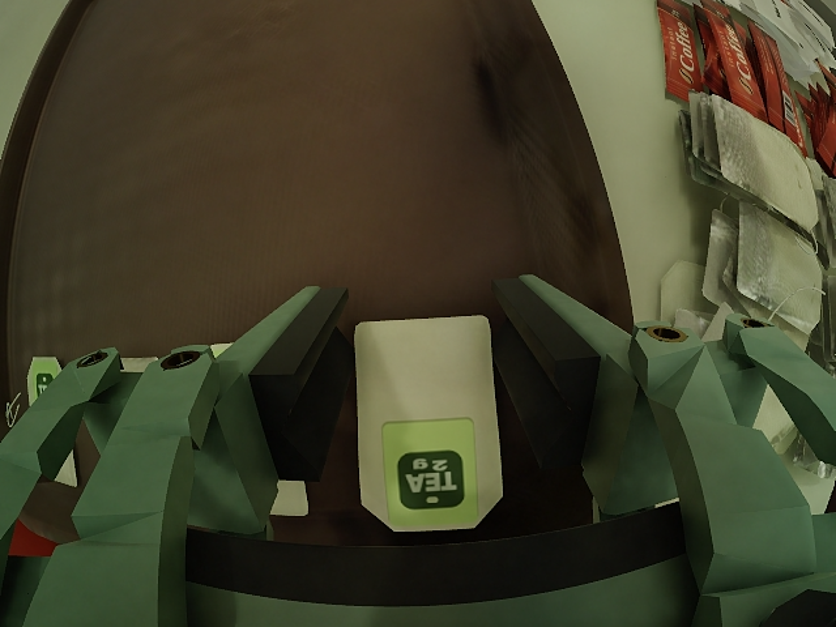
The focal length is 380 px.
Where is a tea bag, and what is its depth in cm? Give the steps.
Pixel: (419, 455)
Edges: (358, 428), (497, 420)
Apparent size = √((497 - 358)² + (428 - 420)²) = 139 px
True size ≈ 3.8 cm
Depth = focal length · true size / apparent size = 380 · 3.8 / 139 = 10.4 cm
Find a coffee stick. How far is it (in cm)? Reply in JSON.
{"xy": [674, 22], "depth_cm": 13.5}
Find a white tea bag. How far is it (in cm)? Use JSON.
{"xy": [783, 166], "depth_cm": 8.8}
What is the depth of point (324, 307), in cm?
8.3
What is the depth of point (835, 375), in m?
0.09
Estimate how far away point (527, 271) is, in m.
0.12
